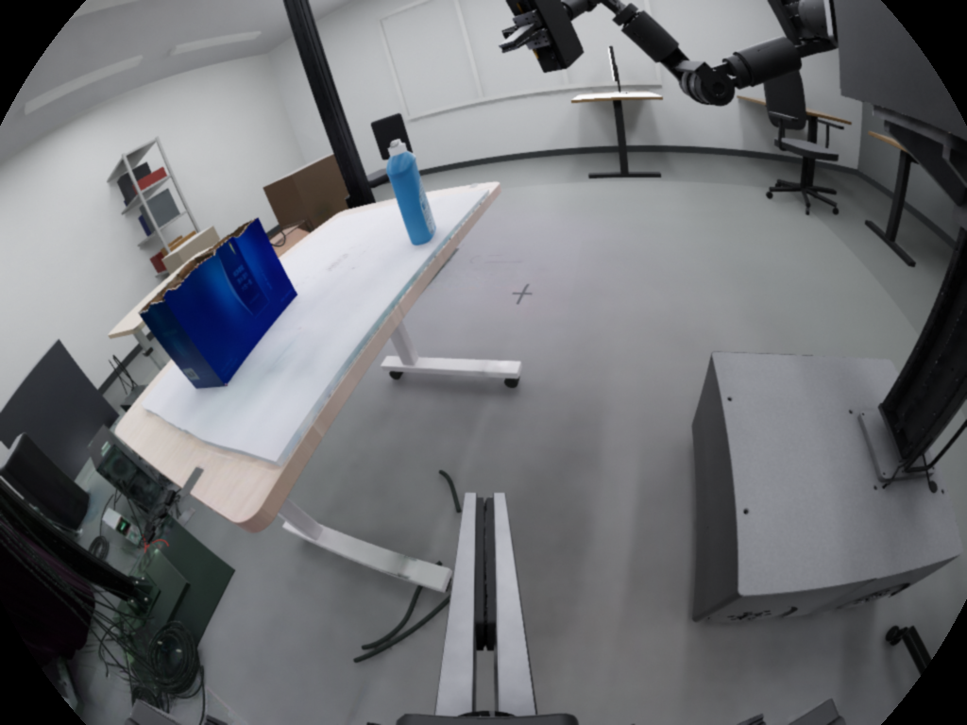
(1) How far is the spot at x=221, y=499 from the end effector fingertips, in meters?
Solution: 0.359 meters.
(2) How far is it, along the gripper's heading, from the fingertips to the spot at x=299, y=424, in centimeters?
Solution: 21.0 centimeters.
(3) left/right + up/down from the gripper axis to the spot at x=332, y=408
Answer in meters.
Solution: Left 0.175 meters / down 0.133 meters.
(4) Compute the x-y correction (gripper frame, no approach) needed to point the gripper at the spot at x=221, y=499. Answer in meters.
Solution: Left 0.285 meters / down 0.176 meters.
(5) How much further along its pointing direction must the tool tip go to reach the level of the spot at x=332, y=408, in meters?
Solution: 0.254 meters.
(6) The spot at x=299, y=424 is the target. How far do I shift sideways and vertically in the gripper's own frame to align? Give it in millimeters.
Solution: Left 198 millimeters / down 125 millimeters.
